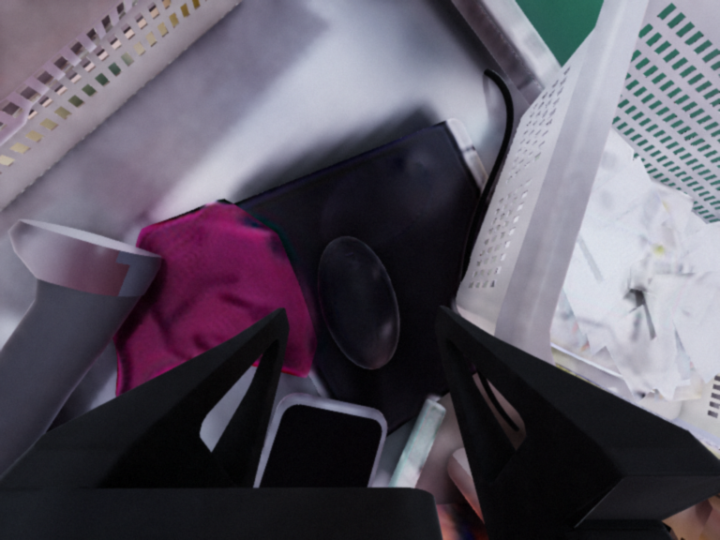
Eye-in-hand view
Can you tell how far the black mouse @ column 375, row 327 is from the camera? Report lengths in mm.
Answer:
roughly 167 mm
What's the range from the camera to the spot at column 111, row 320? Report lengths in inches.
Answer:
roughly 5.2 in
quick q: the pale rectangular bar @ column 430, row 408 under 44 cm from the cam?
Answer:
yes
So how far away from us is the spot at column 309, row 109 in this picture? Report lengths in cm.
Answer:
roughly 20.0 cm
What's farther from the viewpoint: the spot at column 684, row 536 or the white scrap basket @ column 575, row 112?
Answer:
the spot at column 684, row 536
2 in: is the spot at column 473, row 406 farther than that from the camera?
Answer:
yes
